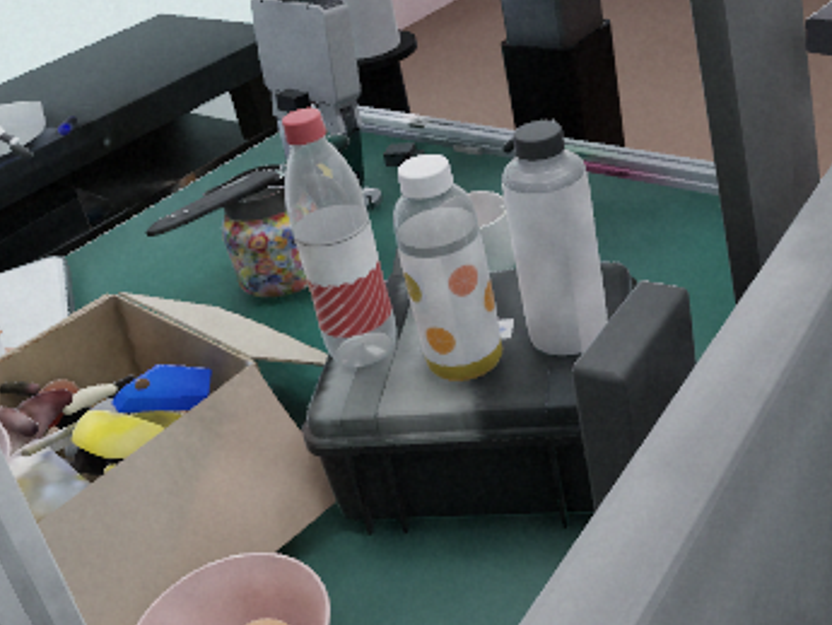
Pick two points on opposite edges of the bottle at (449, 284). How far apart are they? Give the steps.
True size: about 6.5 cm
Endpoints: (407, 294), (489, 275)
Size in pixels = sqrt((489 - 407)^2 + (294 - 275)^2) = 84 px
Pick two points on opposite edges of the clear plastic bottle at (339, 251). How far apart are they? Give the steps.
True size: about 6.0 cm
Endpoints: (301, 263), (373, 242)
Size in pixels = sqrt((373 - 301)^2 + (263 - 242)^2) = 75 px
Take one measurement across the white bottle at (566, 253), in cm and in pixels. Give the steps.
True size: about 6.4 cm
Endpoints: (516, 261), (597, 249)
Size in pixels = sqrt((597 - 516)^2 + (261 - 249)^2) = 82 px
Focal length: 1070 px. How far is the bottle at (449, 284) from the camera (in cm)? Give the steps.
Depth = focal length * true size / size in pixels = 1070 * 6.5 / 84 = 82.8 cm
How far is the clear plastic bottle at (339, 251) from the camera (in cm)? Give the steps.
Depth = focal length * true size / size in pixels = 1070 * 6.0 / 75 = 85.6 cm
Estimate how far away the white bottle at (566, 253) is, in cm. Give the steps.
Depth = focal length * true size / size in pixels = 1070 * 6.4 / 82 = 83.5 cm
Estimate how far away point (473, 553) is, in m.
0.866
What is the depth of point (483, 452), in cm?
84.9
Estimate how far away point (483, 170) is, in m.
1.478
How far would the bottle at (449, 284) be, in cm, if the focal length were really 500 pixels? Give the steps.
Depth = focal length * true size / size in pixels = 500 * 6.5 / 84 = 38.7 cm
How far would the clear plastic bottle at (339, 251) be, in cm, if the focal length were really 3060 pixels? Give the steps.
Depth = focal length * true size / size in pixels = 3060 * 6.0 / 75 = 244.8 cm
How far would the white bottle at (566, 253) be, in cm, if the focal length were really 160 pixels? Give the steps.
Depth = focal length * true size / size in pixels = 160 * 6.4 / 82 = 12.5 cm
